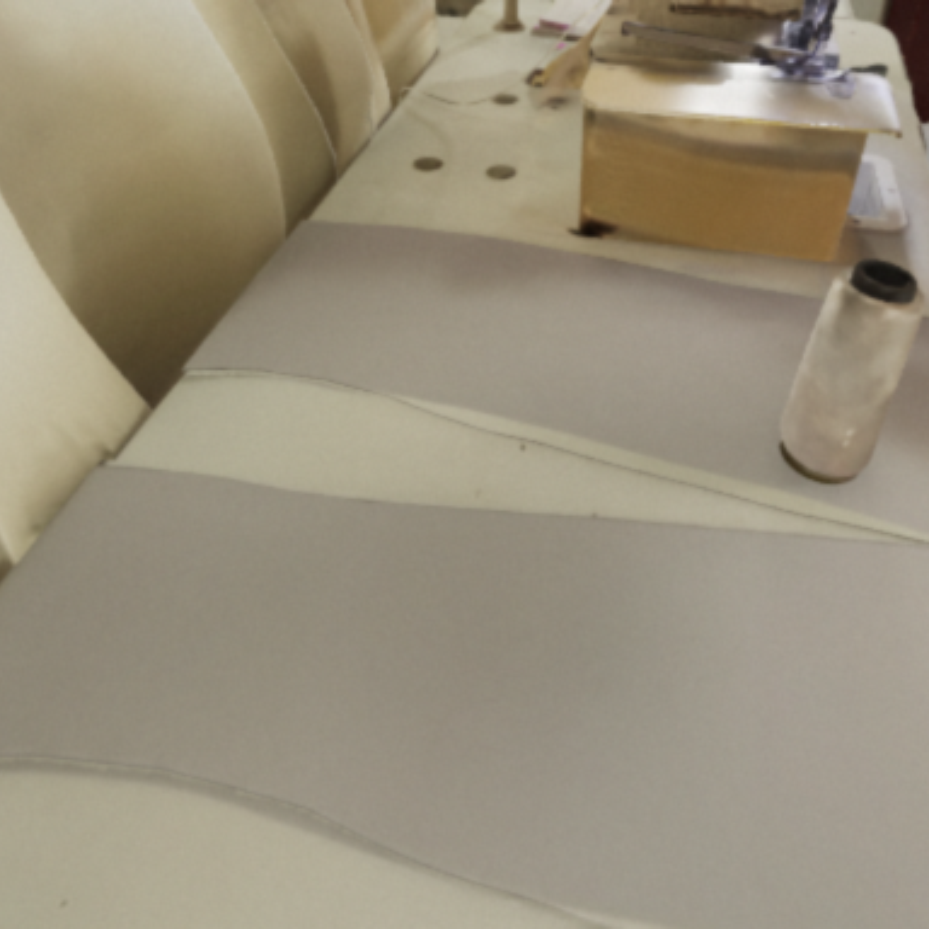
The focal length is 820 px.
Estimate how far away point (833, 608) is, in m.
0.39
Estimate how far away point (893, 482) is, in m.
0.45
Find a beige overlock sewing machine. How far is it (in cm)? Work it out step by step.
Position in the image: (772, 119)
Endpoints: (583, 130), (901, 130)
Size in the image = 901 - 583 = 318 px
Actual size ≈ 21.2 cm
Depth = focal length × actual size / size in the image = 820 × 21.2 / 318 = 54.7 cm
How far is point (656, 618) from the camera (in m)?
0.38
